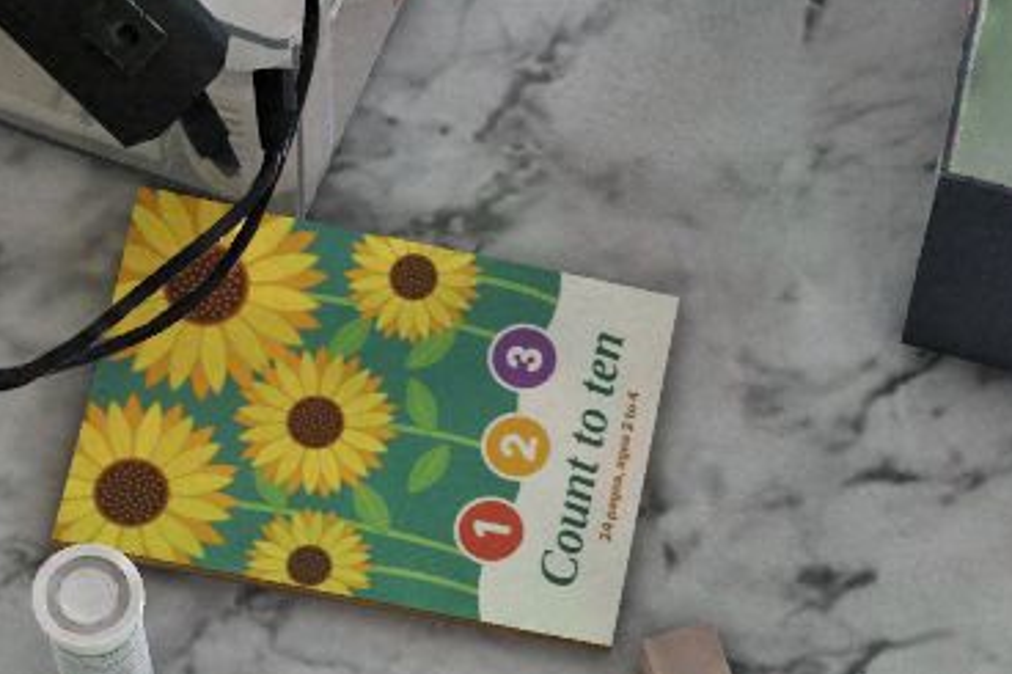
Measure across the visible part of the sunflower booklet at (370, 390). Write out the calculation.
Physical size ≈ 13.0 cm
Edge pixels: (330, 599), (400, 239)
Size in pixels = √((400 − 330)² + (599 − 239)²) = 367 px
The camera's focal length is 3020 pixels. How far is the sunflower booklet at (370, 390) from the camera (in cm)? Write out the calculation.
Distance from the camera = focal length × physical size ÷ size in pixels = 3020 × 13.0 ÷ 367 = 107.0 cm
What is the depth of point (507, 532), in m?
1.02
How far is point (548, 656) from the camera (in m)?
1.01
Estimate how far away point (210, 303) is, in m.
1.04
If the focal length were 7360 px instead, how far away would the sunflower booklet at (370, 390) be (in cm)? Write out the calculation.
Distance from the camera = focal length × physical size ÷ size in pixels = 7360 × 13.0 ÷ 367 = 260.7 cm
